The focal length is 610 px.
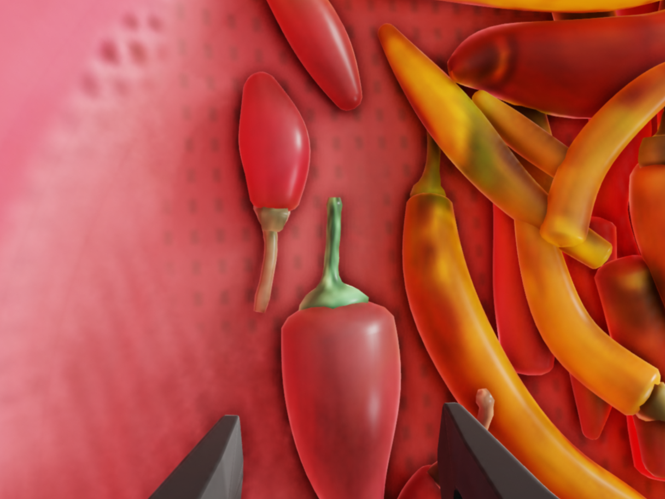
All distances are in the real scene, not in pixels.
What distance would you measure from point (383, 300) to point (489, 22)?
0.249 feet

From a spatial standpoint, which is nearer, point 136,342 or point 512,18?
point 136,342

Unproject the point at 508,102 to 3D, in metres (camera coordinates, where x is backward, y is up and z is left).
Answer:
(-0.143, 0.035, -0.042)

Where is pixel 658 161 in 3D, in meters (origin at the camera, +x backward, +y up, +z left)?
(-0.121, 0.018, -0.065)

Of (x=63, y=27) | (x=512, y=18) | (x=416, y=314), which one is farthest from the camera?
(x=512, y=18)

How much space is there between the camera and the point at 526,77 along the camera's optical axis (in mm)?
135

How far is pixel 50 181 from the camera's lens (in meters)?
0.119

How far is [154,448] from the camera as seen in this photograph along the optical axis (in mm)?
127

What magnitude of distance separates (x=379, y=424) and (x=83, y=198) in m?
0.075

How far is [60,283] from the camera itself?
12.2 cm

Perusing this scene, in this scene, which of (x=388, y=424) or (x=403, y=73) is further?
(x=403, y=73)

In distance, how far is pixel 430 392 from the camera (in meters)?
0.141

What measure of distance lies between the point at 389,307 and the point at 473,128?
44 mm

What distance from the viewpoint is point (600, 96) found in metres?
0.135

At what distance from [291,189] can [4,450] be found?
0.075 meters

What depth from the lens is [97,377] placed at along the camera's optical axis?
12.5cm

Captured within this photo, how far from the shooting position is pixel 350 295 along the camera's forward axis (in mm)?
122
